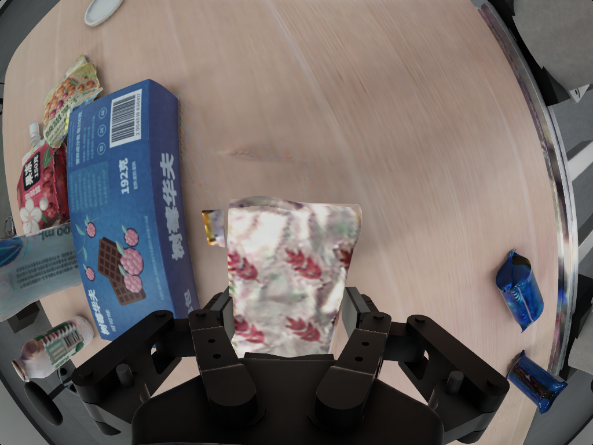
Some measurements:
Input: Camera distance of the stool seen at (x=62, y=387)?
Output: about 34.7 in
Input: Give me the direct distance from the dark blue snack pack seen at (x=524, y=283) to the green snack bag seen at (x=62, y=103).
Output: about 19.0 in
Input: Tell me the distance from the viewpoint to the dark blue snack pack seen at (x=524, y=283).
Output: about 6.7 in
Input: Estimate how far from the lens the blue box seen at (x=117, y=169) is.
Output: about 6.0 in
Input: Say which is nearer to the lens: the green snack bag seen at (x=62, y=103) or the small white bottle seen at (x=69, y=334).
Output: the green snack bag
